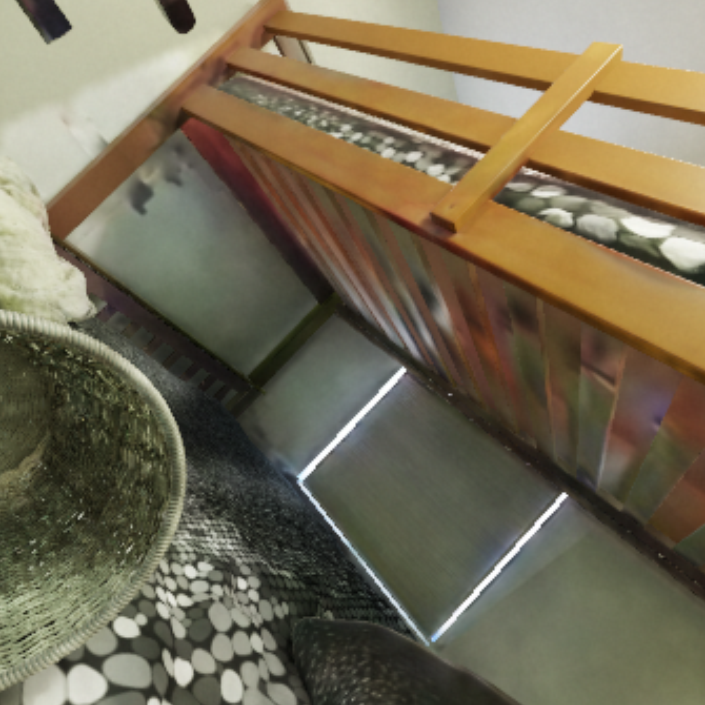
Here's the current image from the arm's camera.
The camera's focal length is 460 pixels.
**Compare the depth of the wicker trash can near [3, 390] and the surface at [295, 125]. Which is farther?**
the surface at [295, 125]

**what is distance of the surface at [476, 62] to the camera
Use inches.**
around 33.9 in

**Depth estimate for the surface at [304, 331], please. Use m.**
around 2.025 m

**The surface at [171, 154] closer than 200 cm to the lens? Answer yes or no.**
yes

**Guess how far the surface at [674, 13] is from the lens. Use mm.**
around 1252 mm

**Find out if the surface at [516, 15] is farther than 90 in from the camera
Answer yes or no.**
no

